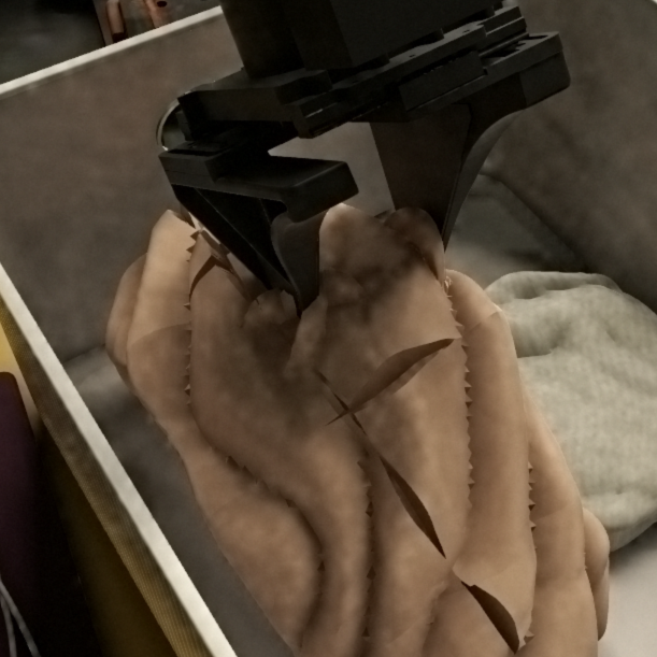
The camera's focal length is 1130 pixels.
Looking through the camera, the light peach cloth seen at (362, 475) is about 39 centimeters away.
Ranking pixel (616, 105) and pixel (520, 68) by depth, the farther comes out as pixel (616, 105).
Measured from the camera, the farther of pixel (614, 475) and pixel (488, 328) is pixel (614, 475).
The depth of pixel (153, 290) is 44 centimeters.
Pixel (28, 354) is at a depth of 41 centimeters.
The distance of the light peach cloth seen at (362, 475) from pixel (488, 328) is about 7 centimeters.
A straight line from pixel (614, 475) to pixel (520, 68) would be 21 centimeters long.
